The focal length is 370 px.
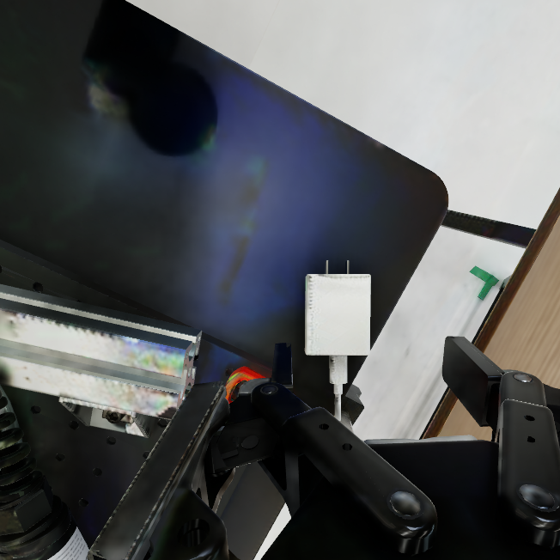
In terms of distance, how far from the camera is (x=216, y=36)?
89.4 centimetres

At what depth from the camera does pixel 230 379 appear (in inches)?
8.77

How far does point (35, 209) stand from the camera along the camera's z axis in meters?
0.237

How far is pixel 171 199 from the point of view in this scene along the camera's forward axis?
23.4cm

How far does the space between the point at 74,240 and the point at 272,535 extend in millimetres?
1126

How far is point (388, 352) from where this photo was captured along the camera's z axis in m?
0.974

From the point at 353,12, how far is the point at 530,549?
1.061 m

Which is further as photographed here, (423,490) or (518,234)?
(518,234)

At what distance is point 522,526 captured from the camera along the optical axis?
62 millimetres

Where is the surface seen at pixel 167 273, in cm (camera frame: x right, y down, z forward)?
(-7.0, -0.3, 23.9)

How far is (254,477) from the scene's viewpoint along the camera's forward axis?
0.834 ft

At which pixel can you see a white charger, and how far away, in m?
(343,313), 0.211 m

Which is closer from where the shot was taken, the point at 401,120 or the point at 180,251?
the point at 180,251

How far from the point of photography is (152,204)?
23.4cm

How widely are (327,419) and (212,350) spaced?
14.9 centimetres

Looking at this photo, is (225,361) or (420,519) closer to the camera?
(420,519)

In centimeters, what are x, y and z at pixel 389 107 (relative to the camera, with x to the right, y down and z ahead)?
(26.8, -41.3, 90.2)

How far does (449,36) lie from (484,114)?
198 mm
